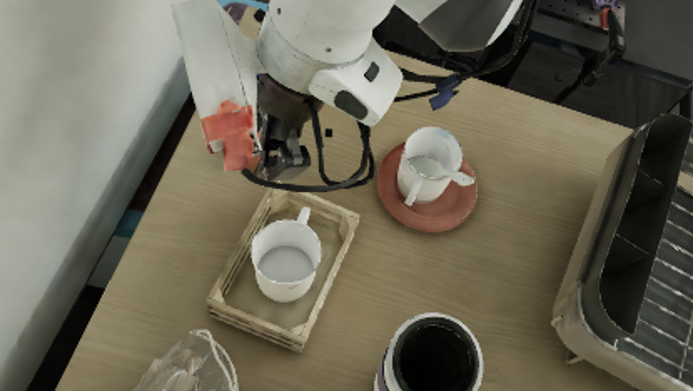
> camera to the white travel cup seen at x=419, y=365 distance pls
Approximately 68.8 centimetres.
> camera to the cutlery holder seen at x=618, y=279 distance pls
Approximately 66.8 centimetres.
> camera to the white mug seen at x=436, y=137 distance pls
Approximately 76.0 centimetres.
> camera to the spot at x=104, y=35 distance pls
Approximately 65.8 centimetres.
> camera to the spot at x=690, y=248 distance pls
Approximately 76.6 centimetres.
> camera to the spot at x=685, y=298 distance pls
Approximately 71.7 centimetres.
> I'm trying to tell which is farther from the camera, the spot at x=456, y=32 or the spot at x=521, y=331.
The spot at x=521, y=331.
